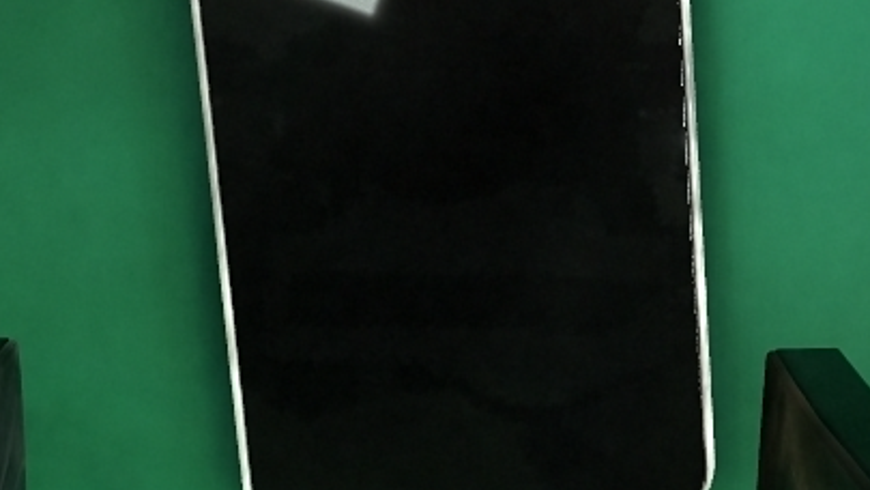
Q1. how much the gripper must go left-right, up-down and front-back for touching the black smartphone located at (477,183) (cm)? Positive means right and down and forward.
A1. [1.1, -1.2, 6.0]

